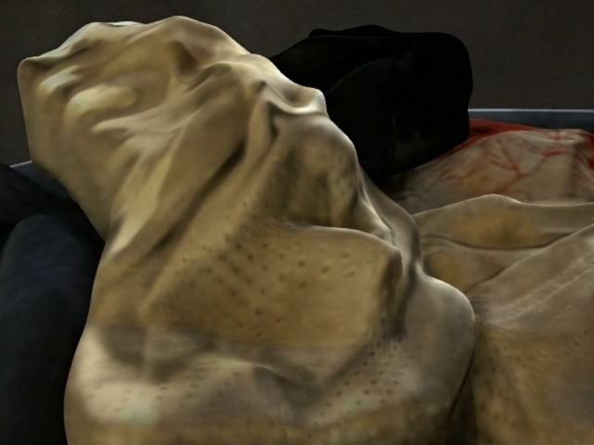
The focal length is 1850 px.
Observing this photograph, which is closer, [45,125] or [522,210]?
[522,210]

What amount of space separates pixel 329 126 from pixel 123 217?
6.6cm

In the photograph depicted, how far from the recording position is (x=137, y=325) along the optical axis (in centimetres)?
51.4

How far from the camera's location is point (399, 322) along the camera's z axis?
1.701 feet

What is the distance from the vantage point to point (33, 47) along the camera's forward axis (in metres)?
1.473

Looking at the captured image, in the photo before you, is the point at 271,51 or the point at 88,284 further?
the point at 271,51

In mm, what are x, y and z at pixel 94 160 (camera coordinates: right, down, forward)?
(-63, -19, 577)

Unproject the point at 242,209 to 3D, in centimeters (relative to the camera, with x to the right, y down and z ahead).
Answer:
(-1.5, -0.4, 52.3)

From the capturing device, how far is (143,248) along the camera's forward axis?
1.716 ft

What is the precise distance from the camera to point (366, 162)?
0.568 metres

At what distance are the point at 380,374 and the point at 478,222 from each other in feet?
0.311

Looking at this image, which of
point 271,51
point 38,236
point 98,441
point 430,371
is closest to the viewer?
point 98,441

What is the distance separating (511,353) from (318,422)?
0.076m

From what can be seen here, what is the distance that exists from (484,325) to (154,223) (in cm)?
10.0

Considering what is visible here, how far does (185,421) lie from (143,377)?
2.3 cm

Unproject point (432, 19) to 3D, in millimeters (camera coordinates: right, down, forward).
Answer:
(106, -158, 1442)

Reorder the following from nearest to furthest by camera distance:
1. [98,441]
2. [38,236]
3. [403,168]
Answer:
[98,441], [38,236], [403,168]

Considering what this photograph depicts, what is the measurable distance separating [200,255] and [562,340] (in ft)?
0.356

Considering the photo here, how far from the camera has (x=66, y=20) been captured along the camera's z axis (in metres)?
1.456

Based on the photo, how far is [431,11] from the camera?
1437mm

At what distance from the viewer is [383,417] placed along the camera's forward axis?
0.492 meters

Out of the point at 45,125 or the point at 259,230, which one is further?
the point at 45,125

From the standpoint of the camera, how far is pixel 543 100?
1.487 metres
